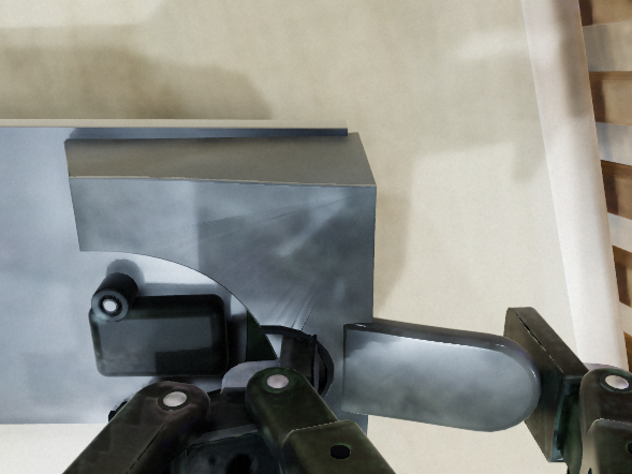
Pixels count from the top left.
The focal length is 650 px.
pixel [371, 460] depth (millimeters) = 92
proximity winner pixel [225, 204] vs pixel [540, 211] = pixel [225, 204]
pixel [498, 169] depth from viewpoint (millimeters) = 219
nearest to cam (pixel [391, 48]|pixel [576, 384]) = pixel [576, 384]
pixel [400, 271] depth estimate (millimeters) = 227
